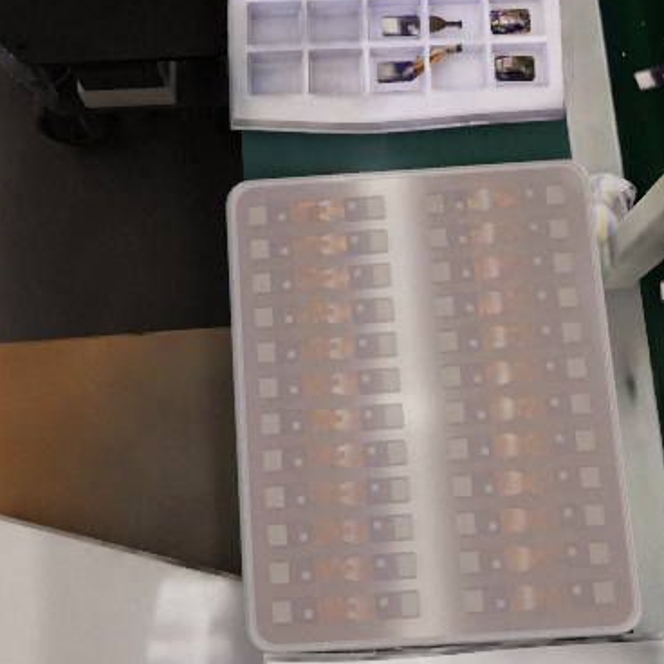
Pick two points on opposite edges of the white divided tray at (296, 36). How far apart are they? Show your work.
Real size: about 32.7 cm
Edge pixels: (229, 55), (560, 55)
Size in the image = 560 - 229 = 331 px
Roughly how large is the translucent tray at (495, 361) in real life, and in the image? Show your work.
Real size: about 39.9 cm
Edge pixels: (420, 169), (446, 641)
Size in the image = sqrt((446 - 420)^2 + (641 - 169)^2) = 473 px
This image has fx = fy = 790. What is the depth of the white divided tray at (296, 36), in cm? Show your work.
Distance from the camera = focal length * real size / size in the image = 790 * 32.7 / 331 = 78.0 cm
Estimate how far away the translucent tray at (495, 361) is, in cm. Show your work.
Distance from the camera = focal length * real size / size in the image = 790 * 39.9 / 473 = 66.6 cm
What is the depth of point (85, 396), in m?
0.980
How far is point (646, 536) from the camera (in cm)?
71.9
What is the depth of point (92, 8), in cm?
120.6
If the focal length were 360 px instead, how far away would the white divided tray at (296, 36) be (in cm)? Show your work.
Distance from the camera = focal length * real size / size in the image = 360 * 32.7 / 331 = 35.6 cm
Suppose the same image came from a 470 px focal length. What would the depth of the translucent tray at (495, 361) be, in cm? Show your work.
Distance from the camera = focal length * real size / size in the image = 470 * 39.9 / 473 = 39.6 cm
